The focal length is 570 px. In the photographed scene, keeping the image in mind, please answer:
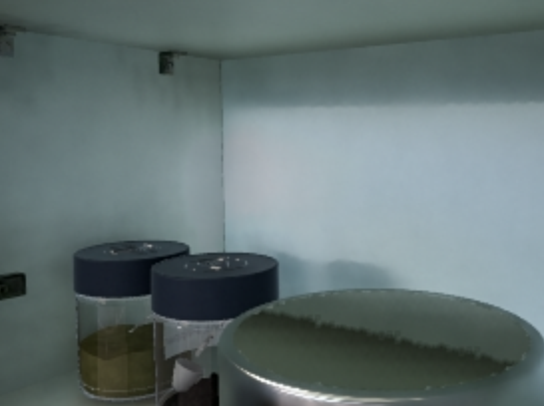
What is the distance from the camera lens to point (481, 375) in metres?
0.11

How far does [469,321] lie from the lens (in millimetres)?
141

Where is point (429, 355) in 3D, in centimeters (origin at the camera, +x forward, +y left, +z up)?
(12.0, -3.5, -3.3)

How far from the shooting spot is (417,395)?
10.2 centimetres

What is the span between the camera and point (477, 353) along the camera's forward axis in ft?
0.39

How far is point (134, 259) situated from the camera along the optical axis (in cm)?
43.5

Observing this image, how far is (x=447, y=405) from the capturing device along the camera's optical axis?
0.10 meters

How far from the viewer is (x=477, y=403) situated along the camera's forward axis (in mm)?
102

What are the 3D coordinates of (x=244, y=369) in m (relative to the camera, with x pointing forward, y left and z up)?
(0.119, 0.004, -0.034)

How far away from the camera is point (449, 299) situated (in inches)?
6.32

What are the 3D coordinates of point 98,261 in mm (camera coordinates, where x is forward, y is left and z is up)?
(436, 120, -42)

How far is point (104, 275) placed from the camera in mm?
435
